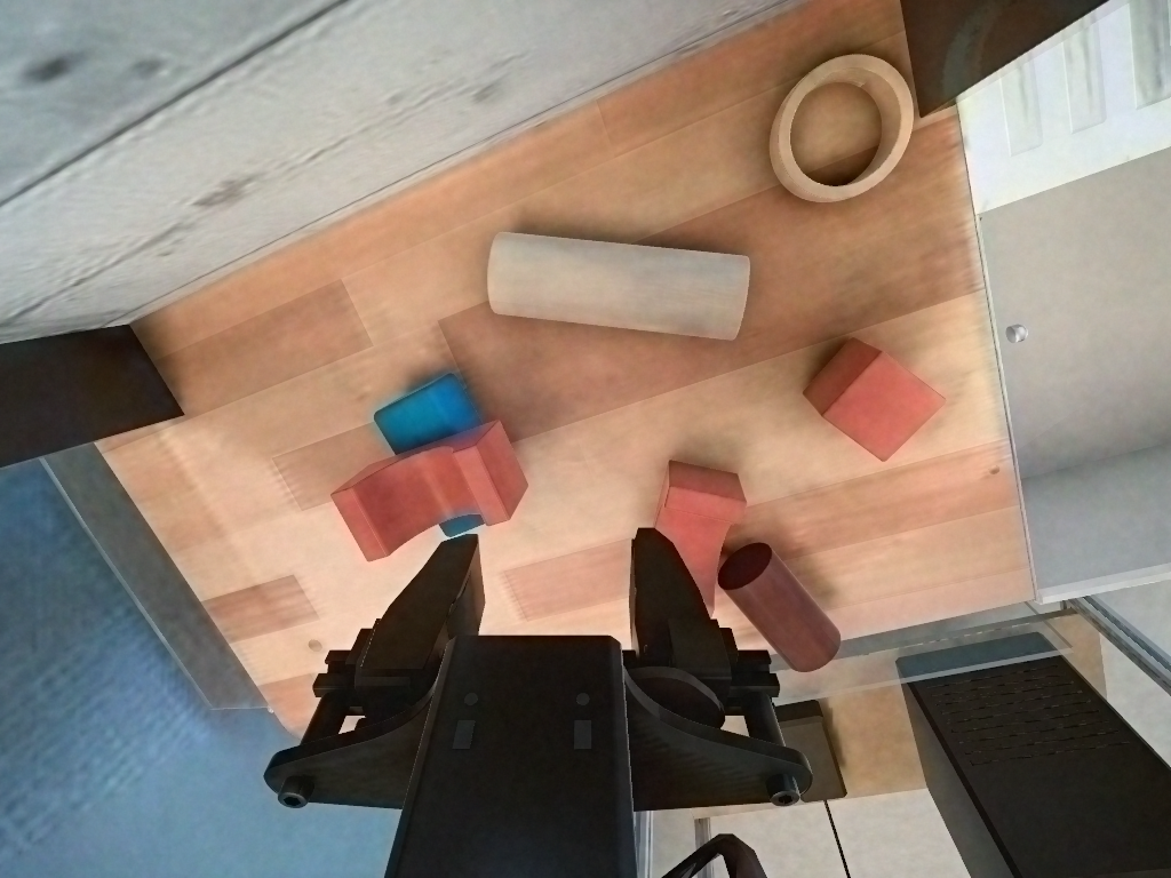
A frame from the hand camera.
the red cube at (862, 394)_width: 28 millimetres
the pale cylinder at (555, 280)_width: 28 millimetres
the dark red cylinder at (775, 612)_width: 27 millimetres
